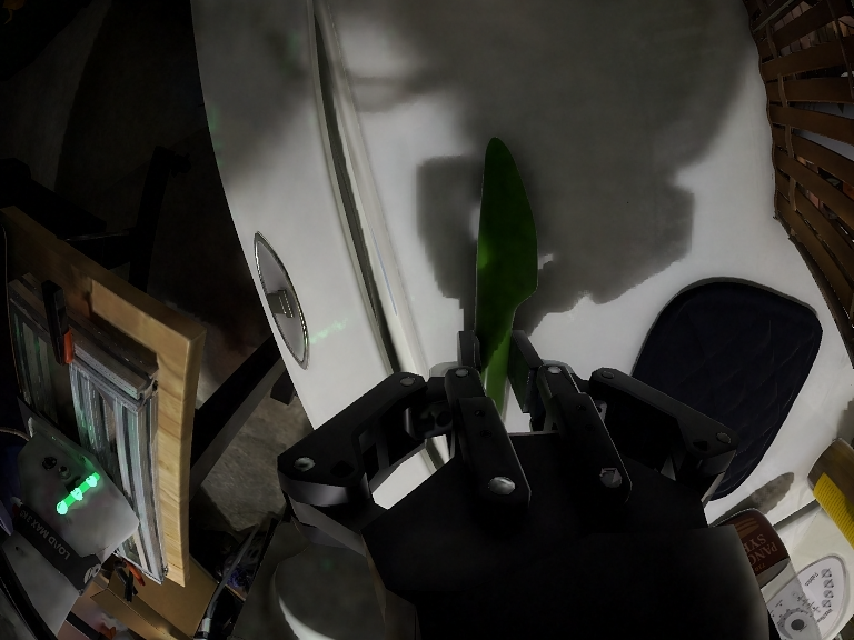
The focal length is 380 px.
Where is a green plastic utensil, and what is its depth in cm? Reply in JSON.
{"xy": [506, 202], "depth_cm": 14.0}
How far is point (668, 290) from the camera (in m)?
0.167
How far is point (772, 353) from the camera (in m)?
0.168
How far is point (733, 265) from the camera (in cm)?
15.8
